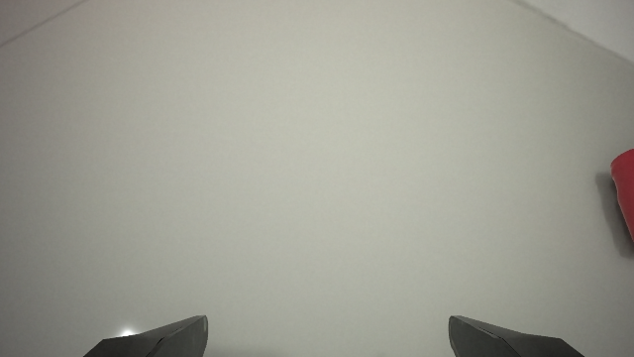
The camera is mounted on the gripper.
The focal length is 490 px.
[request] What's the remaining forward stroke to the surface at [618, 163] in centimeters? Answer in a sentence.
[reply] In the gripper's forward direction, the gap from the tips to the surface at [618, 163] measures 8.2 centimeters.
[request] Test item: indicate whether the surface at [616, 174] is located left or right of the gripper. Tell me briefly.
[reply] Measured against the claw, the surface at [616, 174] lies right.
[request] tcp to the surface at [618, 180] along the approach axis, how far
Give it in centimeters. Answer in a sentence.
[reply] The remaining forward travel before the fingers are even with the surface at [618, 180] is 8.2 centimeters.
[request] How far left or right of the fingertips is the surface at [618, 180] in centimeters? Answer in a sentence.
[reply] Centering the tool tip on the surface at [618, 180] calls for a sideways translation of 12.7 centimeters to the right.
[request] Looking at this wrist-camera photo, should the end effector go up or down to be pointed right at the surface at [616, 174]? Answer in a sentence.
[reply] In image space, the end effector points at the surface at [616, 174] after moving up.
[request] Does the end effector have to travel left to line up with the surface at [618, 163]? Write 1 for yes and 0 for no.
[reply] 0
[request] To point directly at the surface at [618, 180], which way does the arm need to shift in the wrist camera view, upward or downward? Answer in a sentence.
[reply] For the jaws to point directly at the surface at [618, 180], the camera frame direction is up.
